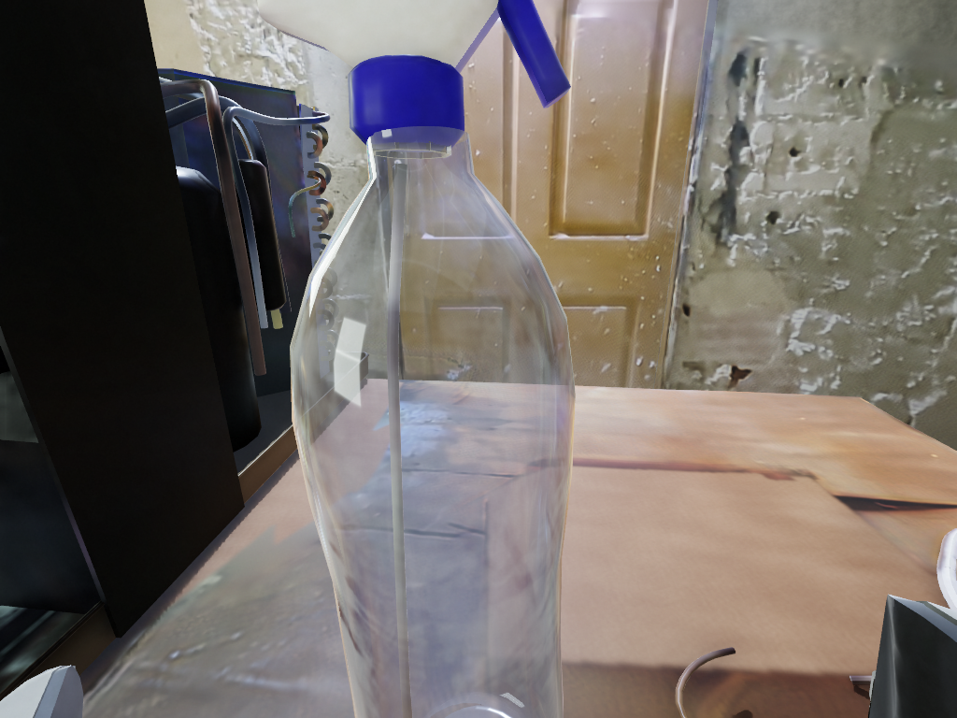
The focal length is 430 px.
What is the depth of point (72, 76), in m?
0.193
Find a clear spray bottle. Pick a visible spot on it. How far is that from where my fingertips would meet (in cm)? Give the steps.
Where the fingertips would meet: pixel (464, 640), depth ≈ 8.5 cm
Clear spray bottle: pixel (453, 326), depth ≈ 8.8 cm
Forward = object depth - fingertip depth = 8.8 - 8.5 = 0.3 cm
Right of the fingertips ≈ -0.2 cm
Down from the fingertips ≈ -6.3 cm
Distance = √(forward² + right² + down²) = √(0.3² + (-0.2)² + (-6.3)²) = 6.3 cm
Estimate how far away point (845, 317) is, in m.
1.302
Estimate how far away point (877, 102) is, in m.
1.122
